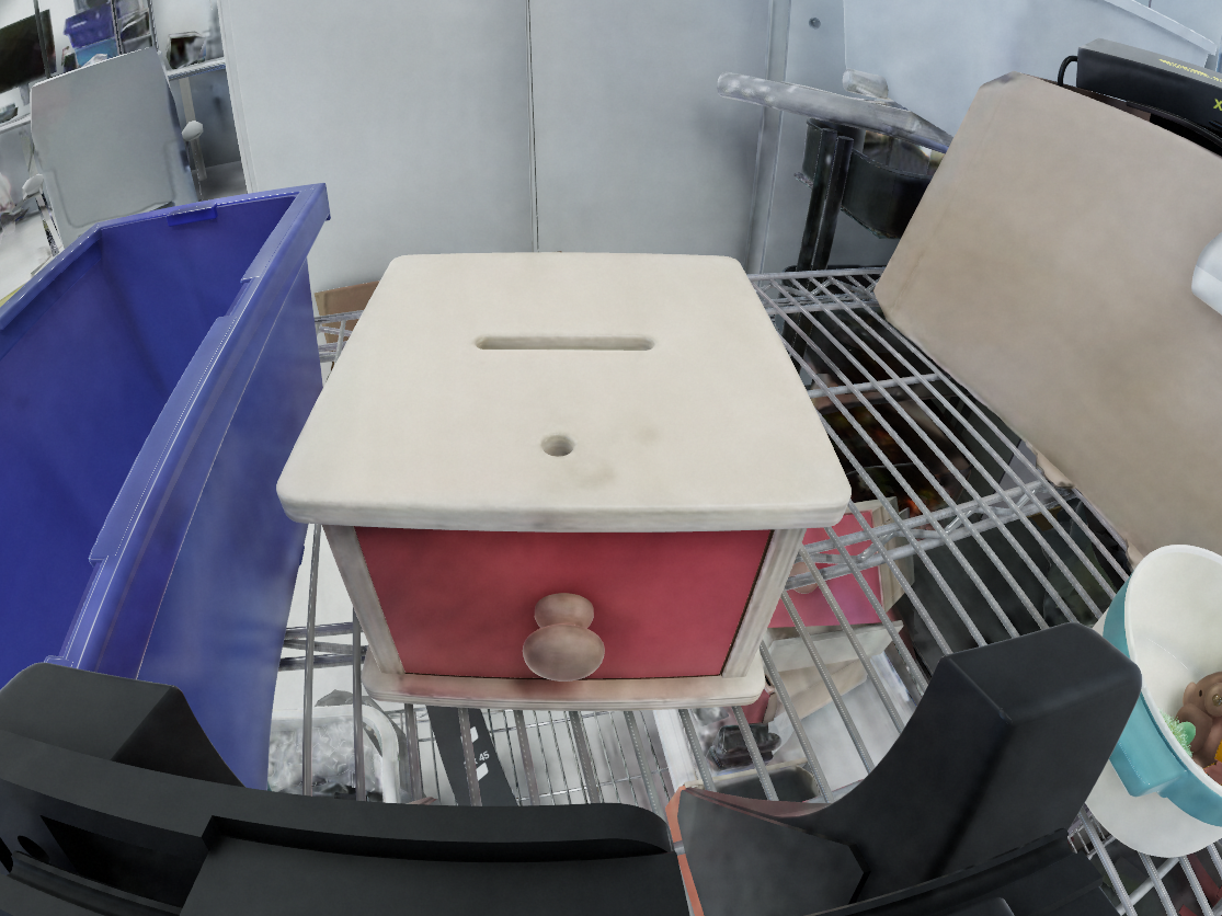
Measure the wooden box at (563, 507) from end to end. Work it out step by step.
Actual span ≈ 17.7 cm
Edge pixels: (563, 253), (563, 711)
Apparent span = 711 - 253 = 458 px
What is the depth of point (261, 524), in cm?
21.3
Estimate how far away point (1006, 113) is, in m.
0.352
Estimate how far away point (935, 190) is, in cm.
40.9
